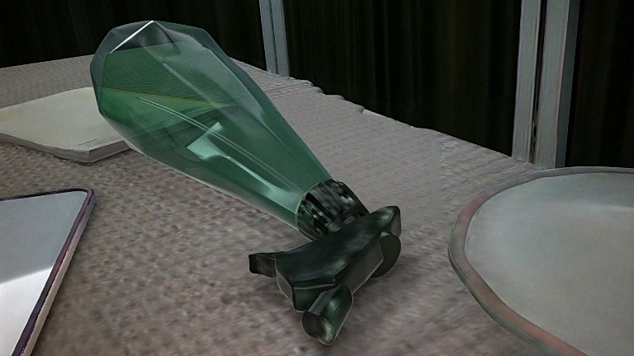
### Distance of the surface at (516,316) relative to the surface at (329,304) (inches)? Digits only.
3.8

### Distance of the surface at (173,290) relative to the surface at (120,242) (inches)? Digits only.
2.5

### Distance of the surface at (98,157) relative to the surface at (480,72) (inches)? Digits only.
16.8

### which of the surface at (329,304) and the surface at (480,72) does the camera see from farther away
surface at (480,72)

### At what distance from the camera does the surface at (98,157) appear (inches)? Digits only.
16.6

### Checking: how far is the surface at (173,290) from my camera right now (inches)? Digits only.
10.0

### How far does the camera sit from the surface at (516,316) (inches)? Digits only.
4.6

